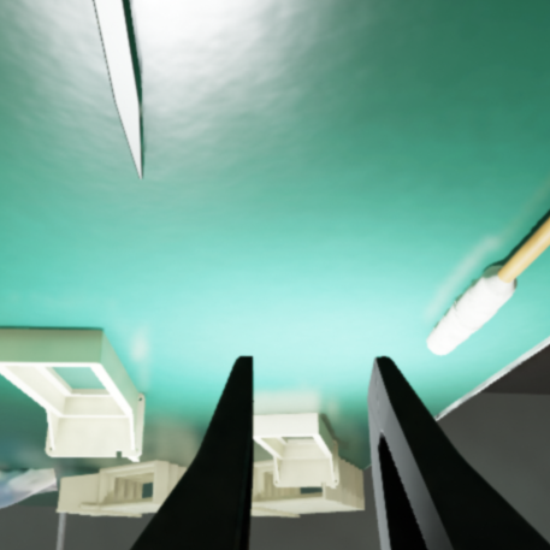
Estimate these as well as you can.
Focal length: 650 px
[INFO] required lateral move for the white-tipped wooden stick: right
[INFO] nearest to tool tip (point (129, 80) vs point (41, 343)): point (129, 80)
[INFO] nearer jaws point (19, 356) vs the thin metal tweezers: thin metal tweezers
